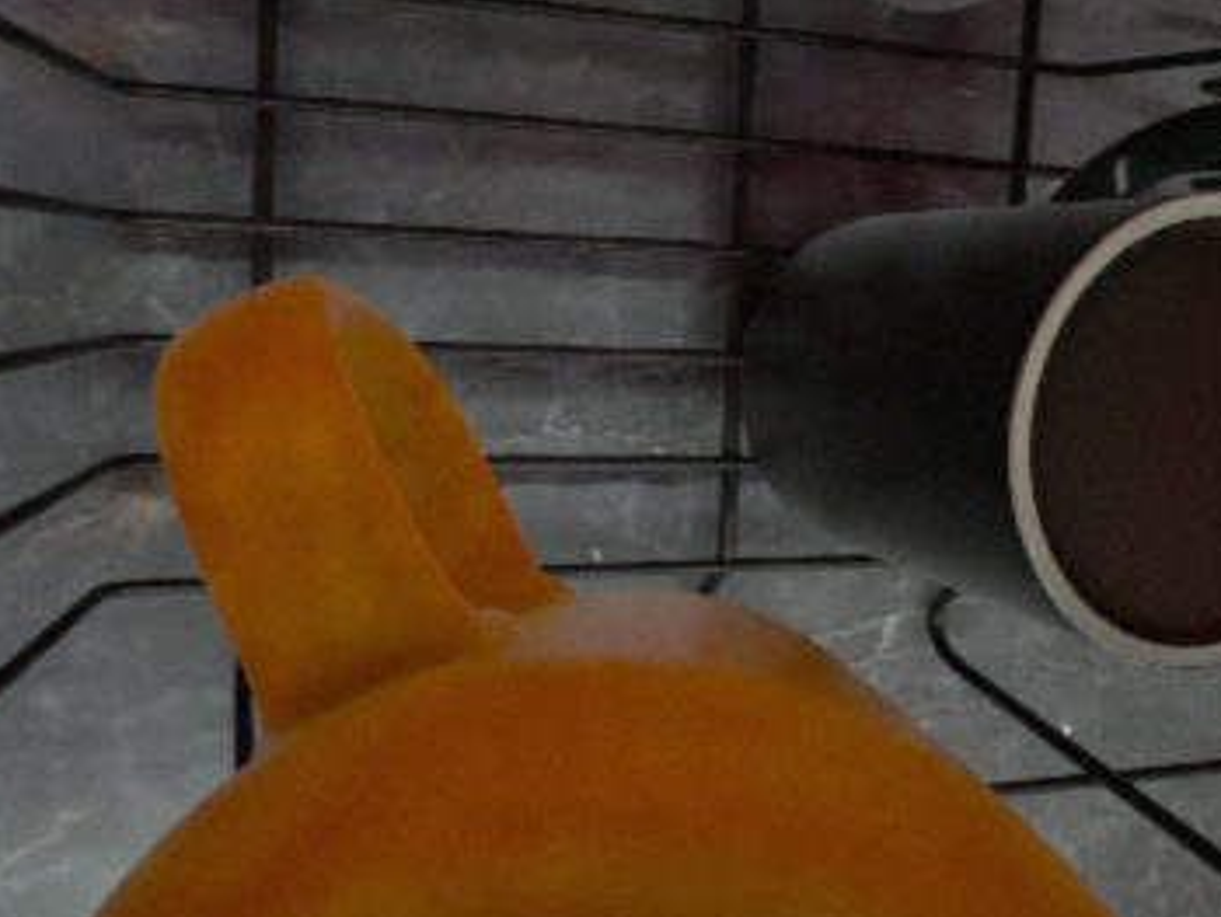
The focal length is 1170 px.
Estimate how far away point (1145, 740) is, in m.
0.35
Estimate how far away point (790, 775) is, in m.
0.07
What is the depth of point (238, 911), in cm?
6.4
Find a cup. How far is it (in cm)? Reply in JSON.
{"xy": [1048, 402], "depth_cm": 18.6}
